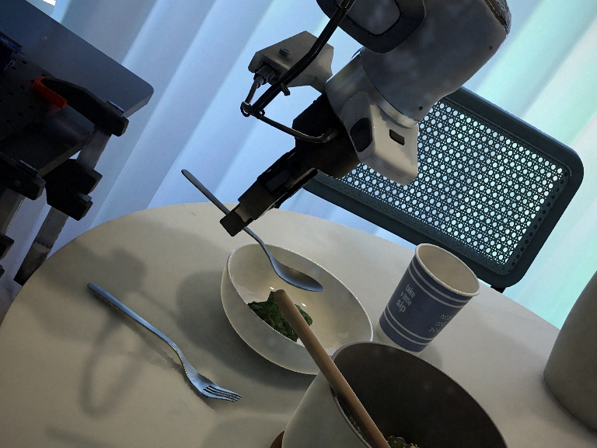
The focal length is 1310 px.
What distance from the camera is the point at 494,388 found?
1.578m

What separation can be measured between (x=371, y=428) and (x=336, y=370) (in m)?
0.073

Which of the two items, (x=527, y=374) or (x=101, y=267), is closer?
(x=101, y=267)

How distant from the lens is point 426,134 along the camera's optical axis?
7.028 ft

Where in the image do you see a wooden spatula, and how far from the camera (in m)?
[357, 412], 1.158 m

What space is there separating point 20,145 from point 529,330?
78.4 cm

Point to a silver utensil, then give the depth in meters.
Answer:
(304, 281), 1.329 meters

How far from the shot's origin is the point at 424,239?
7.227ft

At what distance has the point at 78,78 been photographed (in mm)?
1465

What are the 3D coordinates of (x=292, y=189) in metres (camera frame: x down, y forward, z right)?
(-0.034, 1.275, -0.006)

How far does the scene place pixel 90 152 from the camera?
1.382 m

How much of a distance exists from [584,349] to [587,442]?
0.369ft

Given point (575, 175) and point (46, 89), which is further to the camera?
point (575, 175)

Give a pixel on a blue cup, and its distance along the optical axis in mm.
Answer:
(420, 309), 1484 mm

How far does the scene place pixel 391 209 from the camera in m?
2.181

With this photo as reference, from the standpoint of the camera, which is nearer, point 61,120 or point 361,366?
point 361,366

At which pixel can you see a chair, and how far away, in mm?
[325,183], 2137 mm

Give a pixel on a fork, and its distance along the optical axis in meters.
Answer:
[201, 382], 1.272 meters

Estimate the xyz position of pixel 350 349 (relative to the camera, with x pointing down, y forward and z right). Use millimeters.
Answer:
(119, 1238, 50)

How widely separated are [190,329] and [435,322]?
309 millimetres

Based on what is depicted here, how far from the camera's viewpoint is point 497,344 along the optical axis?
1.676 m

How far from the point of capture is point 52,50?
1488mm
